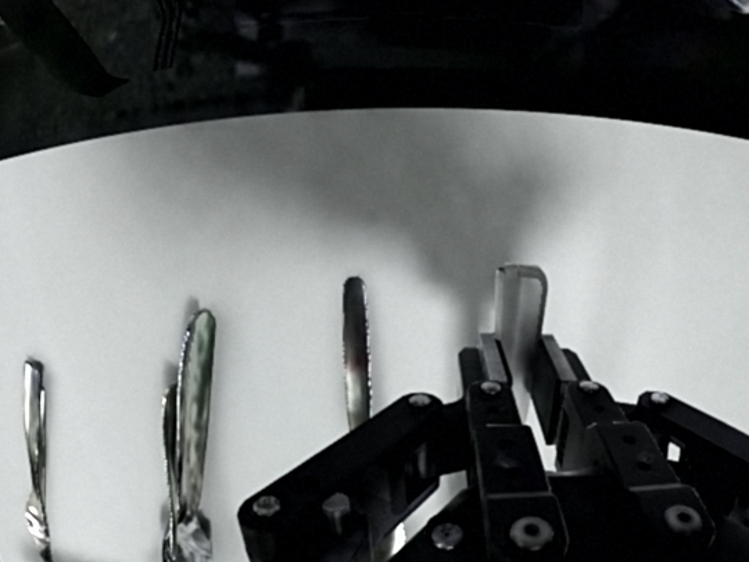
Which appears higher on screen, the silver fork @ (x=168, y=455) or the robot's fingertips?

The robot's fingertips

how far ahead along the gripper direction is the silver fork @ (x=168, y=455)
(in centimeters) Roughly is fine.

2cm

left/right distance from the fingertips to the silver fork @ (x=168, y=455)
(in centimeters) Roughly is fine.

16cm to the left

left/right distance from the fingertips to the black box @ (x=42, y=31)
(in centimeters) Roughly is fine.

19cm to the left

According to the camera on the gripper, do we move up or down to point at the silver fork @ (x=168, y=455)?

Down

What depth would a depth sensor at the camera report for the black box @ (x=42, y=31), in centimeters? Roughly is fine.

13cm

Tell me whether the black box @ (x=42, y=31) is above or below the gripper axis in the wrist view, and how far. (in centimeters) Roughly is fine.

14cm up

